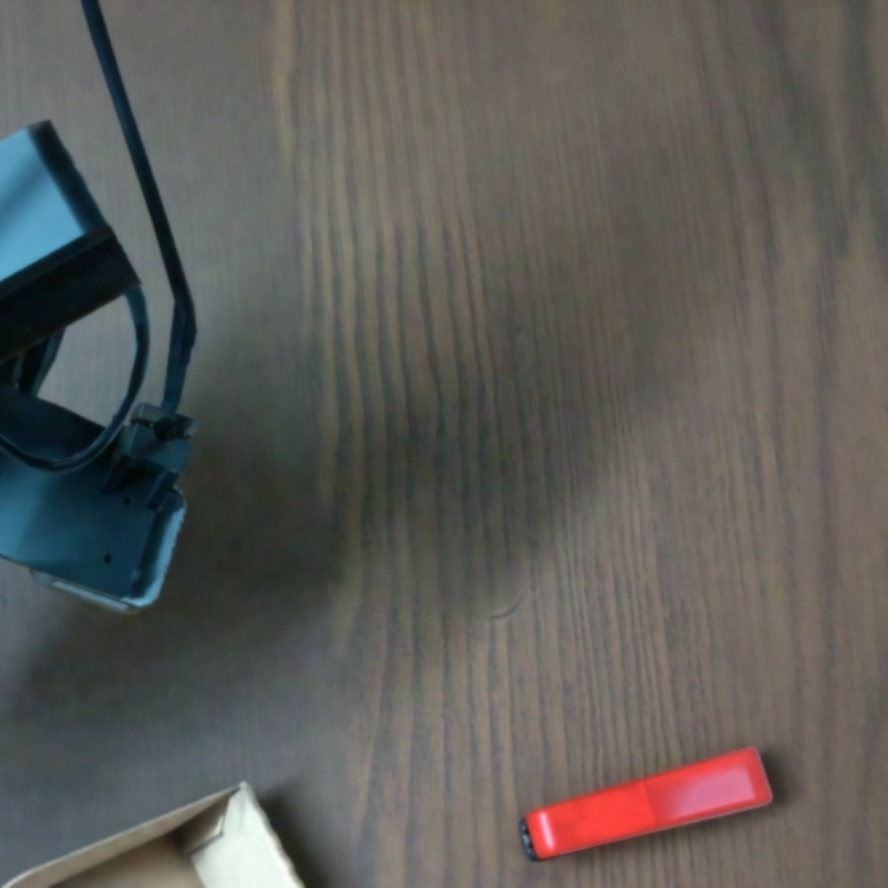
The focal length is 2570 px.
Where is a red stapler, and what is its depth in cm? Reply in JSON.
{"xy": [686, 788], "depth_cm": 103.3}
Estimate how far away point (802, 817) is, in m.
1.069
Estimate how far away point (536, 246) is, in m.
1.122
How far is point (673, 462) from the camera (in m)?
1.103
